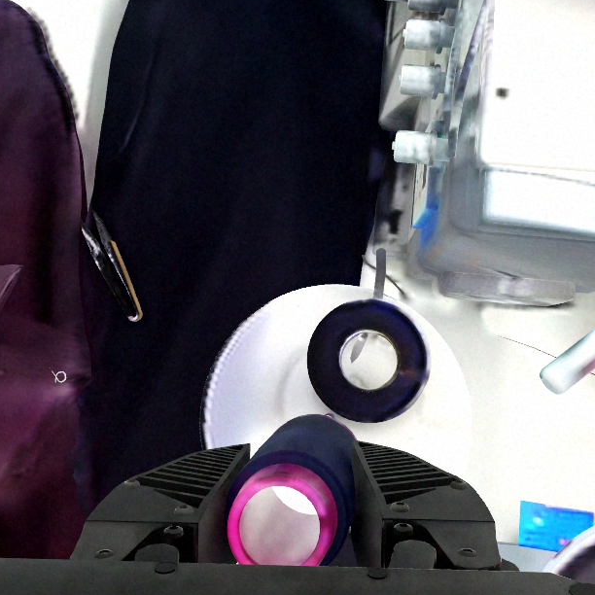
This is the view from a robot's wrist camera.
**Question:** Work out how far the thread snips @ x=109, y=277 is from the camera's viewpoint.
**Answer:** Around 54.3 centimetres.

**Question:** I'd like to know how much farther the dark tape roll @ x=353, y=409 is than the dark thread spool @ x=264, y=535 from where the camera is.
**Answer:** Around 25.3 centimetres.

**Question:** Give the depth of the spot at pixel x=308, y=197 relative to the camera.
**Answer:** Around 54.9 centimetres.

